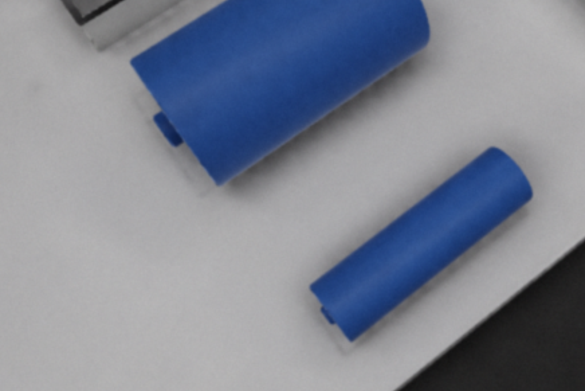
Does the thin long blue cylinder at pixel 397,259 measure less than 30 mm from side to side?
A: No B: Yes
B
longest dimension the thin long blue cylinder at pixel 397,259
A: 101 mm B: 50 mm
B
What is the direct line distance between the large blue cylinder at pixel 329,50 and the thin long blue cylinder at pixel 397,259?
A: 45 mm B: 27 mm
A
The large blue cylinder at pixel 329,50 — depth?
A: 153 mm B: 250 mm C: 408 mm D: 665 mm
A
